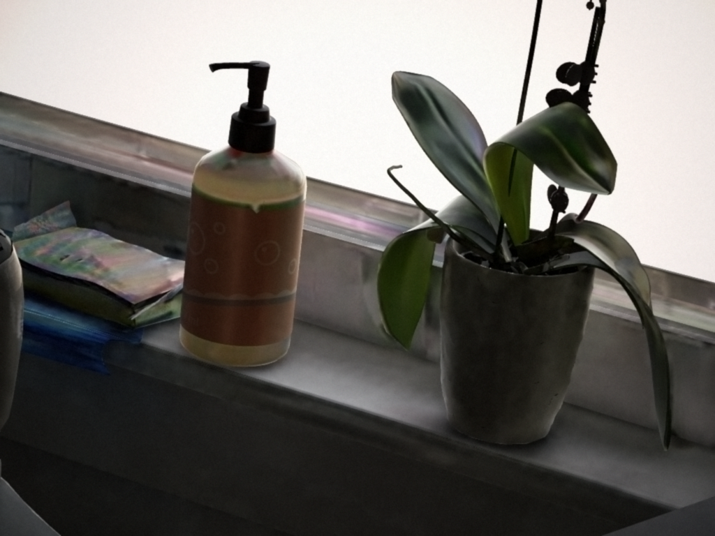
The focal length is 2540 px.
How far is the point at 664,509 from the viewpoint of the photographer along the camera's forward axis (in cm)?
138.8

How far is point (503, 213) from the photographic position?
4.609 ft

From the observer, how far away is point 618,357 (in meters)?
1.485

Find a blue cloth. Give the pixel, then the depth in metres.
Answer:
(52, 319), 1.534 metres

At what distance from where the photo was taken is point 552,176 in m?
1.313

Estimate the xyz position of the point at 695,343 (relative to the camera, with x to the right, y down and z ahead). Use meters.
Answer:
(0.194, 0.043, 1.458)

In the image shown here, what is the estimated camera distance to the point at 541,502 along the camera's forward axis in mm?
1437

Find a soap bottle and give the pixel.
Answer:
[257, 272]

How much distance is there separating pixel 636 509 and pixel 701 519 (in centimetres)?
61.5

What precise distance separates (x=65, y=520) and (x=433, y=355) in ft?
0.892

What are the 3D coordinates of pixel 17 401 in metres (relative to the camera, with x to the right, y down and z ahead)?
(-0.214, 0.084, 1.598)

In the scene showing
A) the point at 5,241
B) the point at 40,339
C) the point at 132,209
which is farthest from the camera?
the point at 132,209

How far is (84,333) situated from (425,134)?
9.77 inches

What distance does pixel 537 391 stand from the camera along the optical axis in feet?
4.664

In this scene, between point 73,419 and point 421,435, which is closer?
point 421,435

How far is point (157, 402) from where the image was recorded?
154.6 cm

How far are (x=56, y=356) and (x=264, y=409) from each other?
13.3cm

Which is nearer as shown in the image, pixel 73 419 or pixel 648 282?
pixel 648 282

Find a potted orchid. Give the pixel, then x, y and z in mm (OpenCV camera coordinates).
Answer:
(510, 380), at (85, 62, 1414)

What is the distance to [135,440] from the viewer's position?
5.123ft
